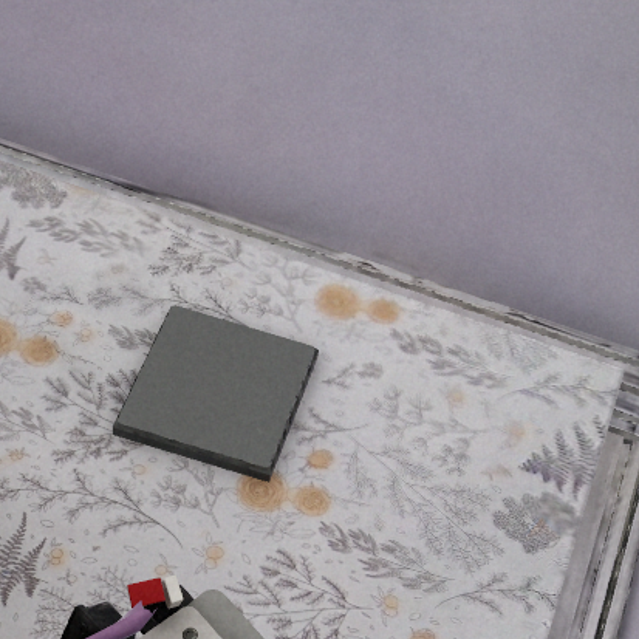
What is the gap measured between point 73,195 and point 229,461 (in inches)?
12.50

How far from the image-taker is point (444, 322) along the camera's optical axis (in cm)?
119.5

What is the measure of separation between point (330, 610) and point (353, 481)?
0.114m

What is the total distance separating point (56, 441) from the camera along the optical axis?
1.090m

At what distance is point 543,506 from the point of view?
1.088 m

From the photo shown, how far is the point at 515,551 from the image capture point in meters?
1.061

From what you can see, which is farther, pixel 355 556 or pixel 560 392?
pixel 560 392

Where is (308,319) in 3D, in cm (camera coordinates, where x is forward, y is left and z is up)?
(118.5, 0.9, 0.0)

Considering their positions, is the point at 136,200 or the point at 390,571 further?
the point at 136,200

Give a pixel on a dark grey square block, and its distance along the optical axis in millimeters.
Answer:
(237,426), 1092 millimeters

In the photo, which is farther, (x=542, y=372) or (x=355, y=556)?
(x=542, y=372)

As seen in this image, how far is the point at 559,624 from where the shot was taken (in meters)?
1.046

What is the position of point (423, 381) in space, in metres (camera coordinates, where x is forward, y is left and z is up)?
(1.154, -0.087, -0.052)

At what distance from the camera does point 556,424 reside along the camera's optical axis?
1137 millimetres

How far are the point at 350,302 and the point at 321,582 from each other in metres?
0.273

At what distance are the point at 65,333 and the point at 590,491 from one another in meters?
0.455

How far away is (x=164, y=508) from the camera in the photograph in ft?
3.479

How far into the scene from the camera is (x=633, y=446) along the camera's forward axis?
1155mm
